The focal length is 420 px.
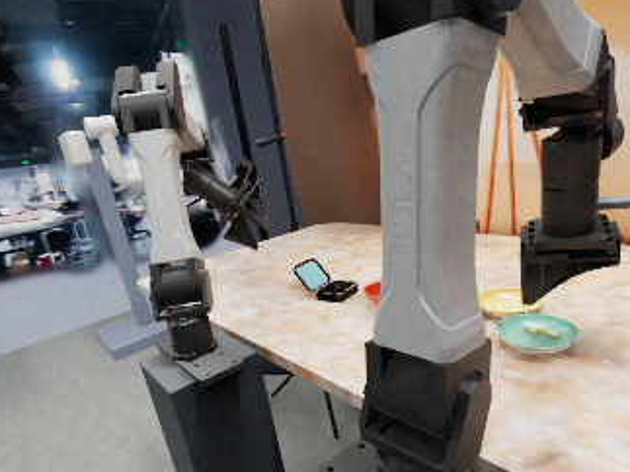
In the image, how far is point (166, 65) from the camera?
27.85 inches

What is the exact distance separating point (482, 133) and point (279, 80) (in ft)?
2.307

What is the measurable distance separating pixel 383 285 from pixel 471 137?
10.8 centimetres

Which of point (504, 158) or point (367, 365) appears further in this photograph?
point (504, 158)

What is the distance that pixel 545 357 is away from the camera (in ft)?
1.635

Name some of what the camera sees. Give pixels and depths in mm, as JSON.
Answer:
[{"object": "pill box", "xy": [311, 277], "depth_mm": 847}, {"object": "green round dish", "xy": [515, 338], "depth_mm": 549}]

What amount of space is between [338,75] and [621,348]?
107.0cm

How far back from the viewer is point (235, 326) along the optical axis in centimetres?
75.1

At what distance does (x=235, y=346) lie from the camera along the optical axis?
677mm

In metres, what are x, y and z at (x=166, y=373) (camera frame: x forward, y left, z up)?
(0.623, 0.221, -0.214)

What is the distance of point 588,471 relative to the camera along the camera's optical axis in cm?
32.5

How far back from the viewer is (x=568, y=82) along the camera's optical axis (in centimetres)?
38.4

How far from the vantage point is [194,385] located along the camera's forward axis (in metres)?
0.584

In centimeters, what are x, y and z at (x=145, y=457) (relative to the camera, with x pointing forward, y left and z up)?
(153.9, 64.1, -85.6)

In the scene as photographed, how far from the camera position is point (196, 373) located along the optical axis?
58.3 cm

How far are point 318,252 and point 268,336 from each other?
497 millimetres
